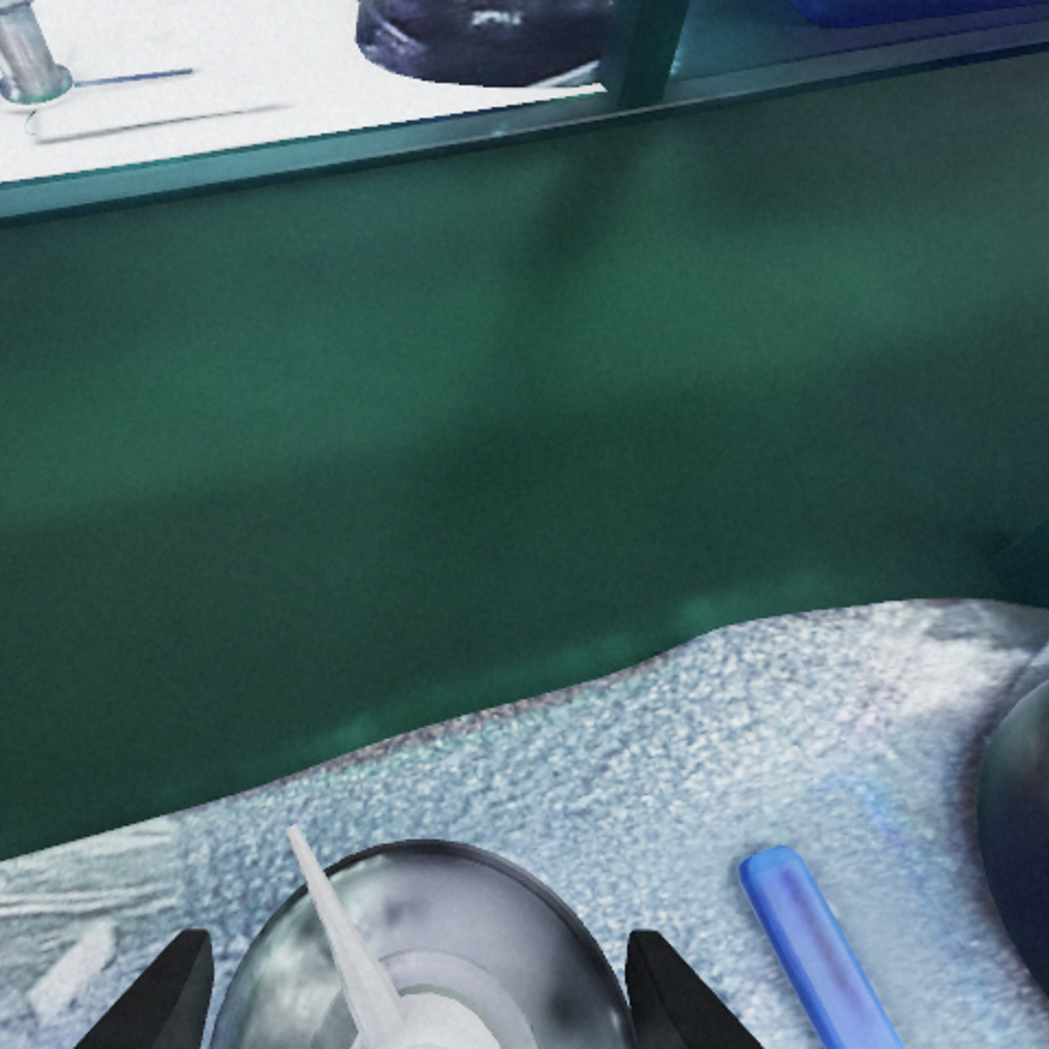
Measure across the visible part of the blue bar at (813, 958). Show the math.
Actual span ≈ 2.5 cm
Opposite edges: (784, 974), (847, 940)
Span in the image = sqrt((847 - 784)^2 + (974 - 940)^2) = 72 px
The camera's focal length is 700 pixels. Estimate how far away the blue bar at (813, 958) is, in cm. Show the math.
Distance = focal length * actual span / span in the image = 700 * 2.5 / 72 = 24.3 cm
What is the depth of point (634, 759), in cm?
28.6
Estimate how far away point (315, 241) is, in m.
0.478
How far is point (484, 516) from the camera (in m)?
0.364
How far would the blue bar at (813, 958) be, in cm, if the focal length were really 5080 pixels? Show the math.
Distance = focal length * actual span / span in the image = 5080 * 2.5 / 72 = 176.4 cm
